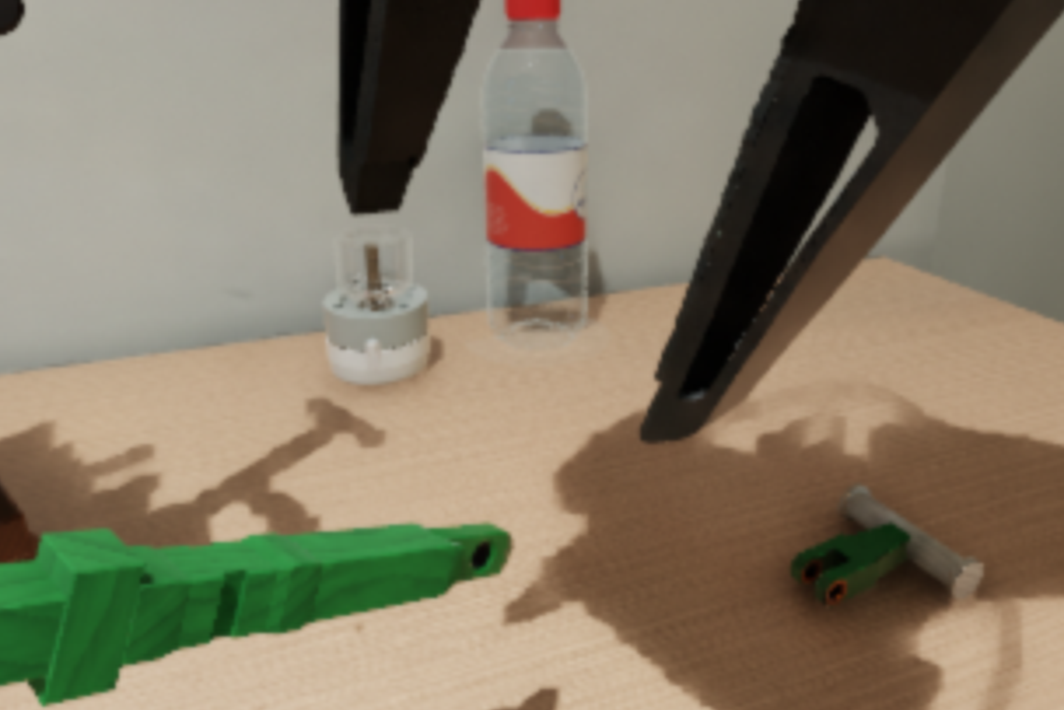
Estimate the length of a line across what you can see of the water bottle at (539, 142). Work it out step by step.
Physical size ≈ 19.7 cm
Opposite edges: (539, 20), (539, 367)
Apparent size = 367 − 20 = 347 px
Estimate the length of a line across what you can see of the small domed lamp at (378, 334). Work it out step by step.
Physical size ≈ 5.6 cm
Opposite edges: (326, 337), (430, 332)
Apparent size = √((430 − 326)² + (337 − 332)²) = 104 px
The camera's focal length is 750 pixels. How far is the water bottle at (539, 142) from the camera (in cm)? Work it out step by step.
Depth = focal length × physical size ÷ apparent size = 750 × 19.7 ÷ 347 = 42.6 cm
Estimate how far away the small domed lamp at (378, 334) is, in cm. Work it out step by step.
Depth = focal length × physical size ÷ apparent size = 750 × 5.6 ÷ 104 = 40.4 cm
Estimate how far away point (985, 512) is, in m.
0.301
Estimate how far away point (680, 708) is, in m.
0.216
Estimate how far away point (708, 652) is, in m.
0.236
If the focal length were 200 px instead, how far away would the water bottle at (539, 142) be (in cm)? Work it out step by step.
Depth = focal length × physical size ÷ apparent size = 200 × 19.7 ÷ 347 = 11.4 cm
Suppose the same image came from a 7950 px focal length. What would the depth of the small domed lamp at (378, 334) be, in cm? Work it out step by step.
Depth = focal length × physical size ÷ apparent size = 7950 × 5.6 ÷ 104 = 428.1 cm
